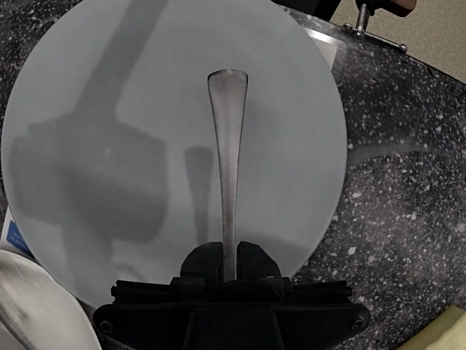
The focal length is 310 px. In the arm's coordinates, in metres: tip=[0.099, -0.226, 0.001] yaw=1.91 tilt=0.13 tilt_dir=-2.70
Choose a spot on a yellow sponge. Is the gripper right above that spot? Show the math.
Yellow sponge: pixel (449, 347)
Spot straight below the gripper: (231, 246)
Error right in the image ≈ 0.179 m
Error up in the image ≈ -0.105 m
Image right, in the arm's axes = (cos(yaw), sin(yaw)) = (cos(1.91), sin(1.91)) = (-0.333, 0.943)
Image up, in the arm's axes = (-sin(yaw), cos(yaw)) = (-0.943, -0.333)
Move = error right · image right + error up · image up = 0.179 · (-0.333, 0.943) + (-0.105) · (-0.943, -0.333) = (0.039, 0.204) m
Target = tip + move = (0.099, -0.226) + (0.039, 0.204) = (0.138, -0.022) m
Length of the move = √(0.039² + 0.204²) = 0.208 m
Lined up (within 0.02 m)? 0.208 ≥ 0.02, so no
